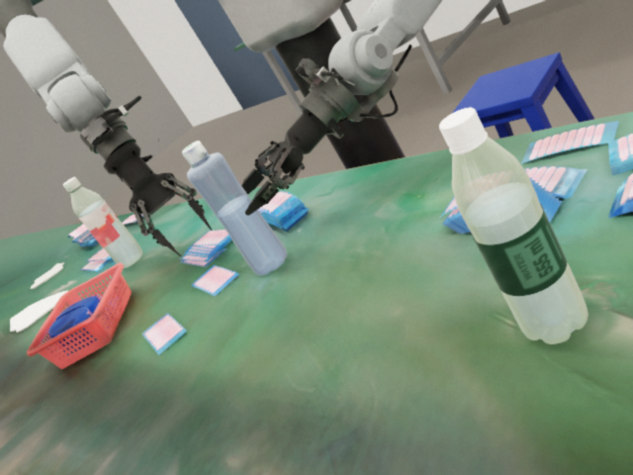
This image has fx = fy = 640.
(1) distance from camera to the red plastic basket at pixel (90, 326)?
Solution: 109.9 cm
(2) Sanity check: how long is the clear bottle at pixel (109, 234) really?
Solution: 20.7 cm
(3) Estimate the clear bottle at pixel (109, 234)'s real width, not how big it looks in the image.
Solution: 6.5 cm
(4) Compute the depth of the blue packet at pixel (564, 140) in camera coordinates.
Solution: 85.7 cm
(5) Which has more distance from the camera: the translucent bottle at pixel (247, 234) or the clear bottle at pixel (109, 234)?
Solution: The clear bottle
